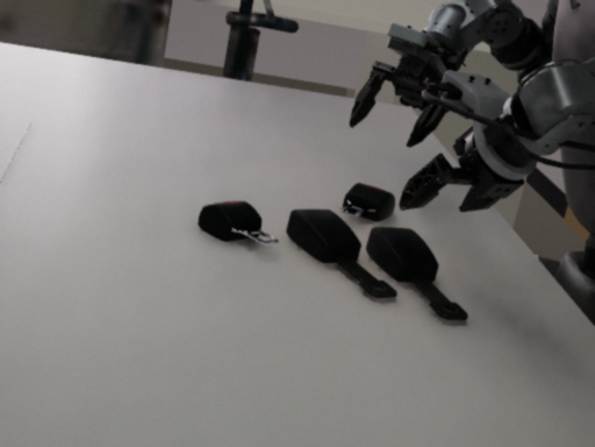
> How far away from the viewer does the point at (x=425, y=161) sit?
Approximately 147.8 centimeters.
> In the actual world, the black seat belt buckle seen at (x=411, y=249) is how far from the black seat belt extender seen at (x=374, y=204)?
That's roughly 15.5 centimeters.
> please estimate depth for the black seat belt extender seen at (x=374, y=204)
It's about 116.3 centimeters away.
> The point at (x=425, y=161) from the point at (x=134, y=241), distance?
Looks like 61.5 centimeters.
> what is distance of the point at (x=504, y=288) to the camera
Its depth is about 105.0 centimeters.
> In this picture, how far from the camera is the black seat belt buckle seen at (x=411, y=249)?
I'd say 101.8 centimeters.
